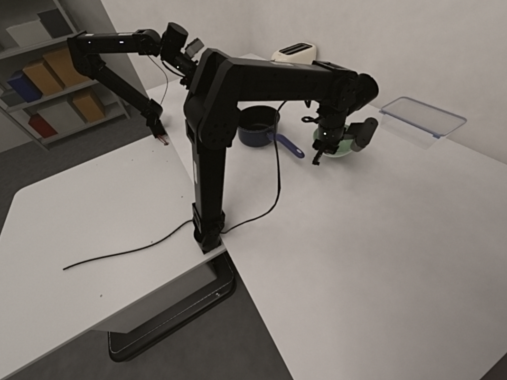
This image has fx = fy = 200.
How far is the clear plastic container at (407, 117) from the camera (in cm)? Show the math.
True size ≈ 13.4 cm
Opposite edges: (412, 144), (427, 104)
Size in pixels = √((427 − 412)² + (144 − 104)²) = 43 px
Depth = focal length × true size ÷ size in pixels = 200 × 13.4 ÷ 43 = 62.3 cm
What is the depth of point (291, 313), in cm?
39.6
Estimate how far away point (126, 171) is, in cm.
81.2
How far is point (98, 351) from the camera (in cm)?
102.6
